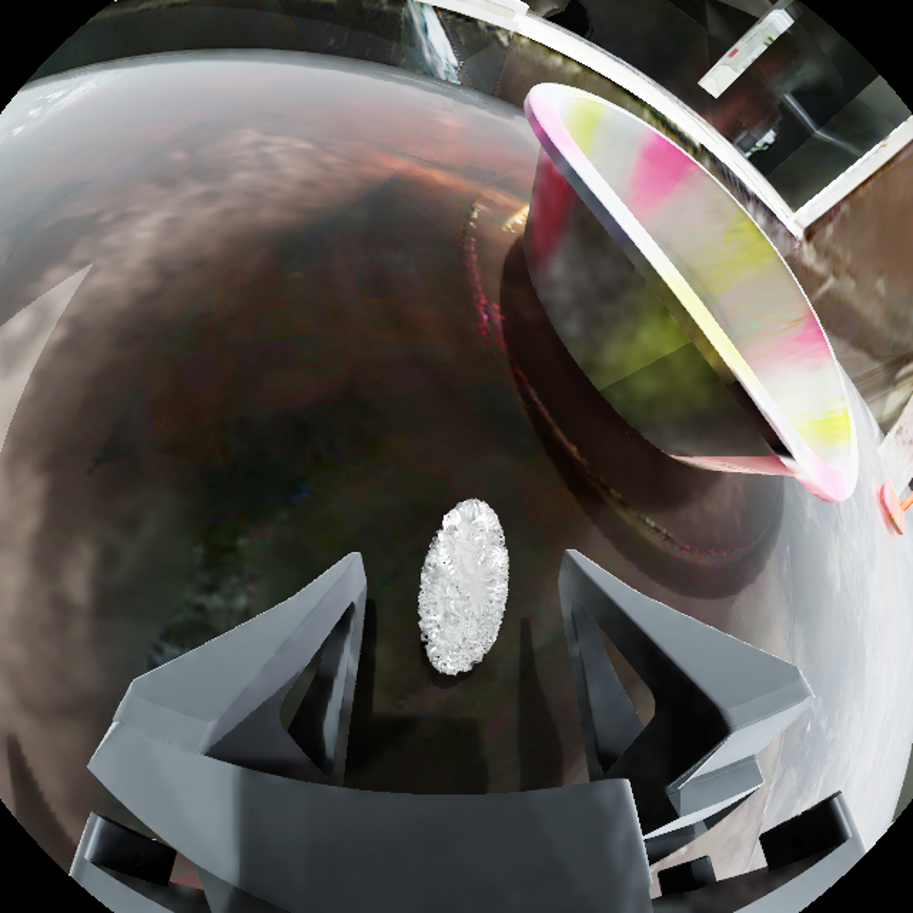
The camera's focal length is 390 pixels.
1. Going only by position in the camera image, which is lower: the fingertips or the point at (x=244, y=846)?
The point at (x=244, y=846).
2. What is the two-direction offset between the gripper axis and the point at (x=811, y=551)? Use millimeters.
367mm right, then 134mm down.
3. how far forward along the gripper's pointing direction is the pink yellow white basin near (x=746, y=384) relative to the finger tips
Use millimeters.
About 14mm.
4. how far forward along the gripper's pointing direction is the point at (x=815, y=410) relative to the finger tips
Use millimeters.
About 115mm.
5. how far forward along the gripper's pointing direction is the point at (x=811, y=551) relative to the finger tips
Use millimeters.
About 121mm.
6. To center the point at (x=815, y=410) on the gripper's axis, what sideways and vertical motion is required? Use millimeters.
271mm right, then 19mm up.
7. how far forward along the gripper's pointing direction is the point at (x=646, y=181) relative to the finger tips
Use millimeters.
About 245mm.
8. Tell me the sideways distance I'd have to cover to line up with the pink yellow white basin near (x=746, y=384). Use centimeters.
9cm right.
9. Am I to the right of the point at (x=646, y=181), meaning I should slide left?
No.
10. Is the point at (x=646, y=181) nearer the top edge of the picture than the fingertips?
Yes.
